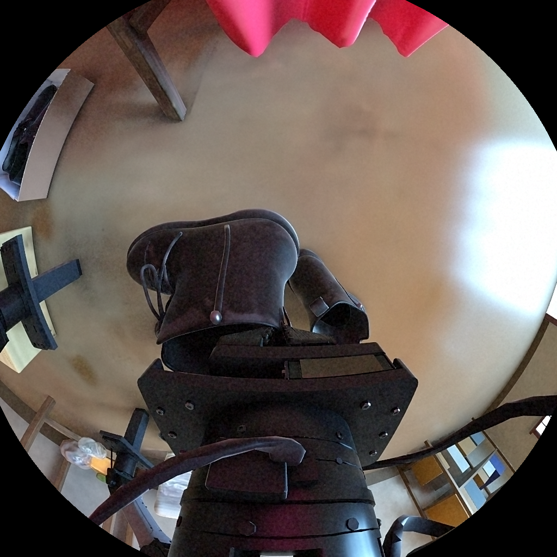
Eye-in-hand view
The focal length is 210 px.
camera-nearest of the point at (241,369) and the brown wooden furniture seen at (167,104) = point at (241,369)
camera-nearest of the point at (312,164) and the point at (256,240) = point at (256,240)
camera-nearest of the point at (231,359) and the point at (115,416) = point at (231,359)
camera-nearest of the point at (256,251) and the point at (352,253) = point at (256,251)
estimated 3D distance, the point at (241,369) to the brown wooden furniture seen at (167,104) (centimetres) = 38.8
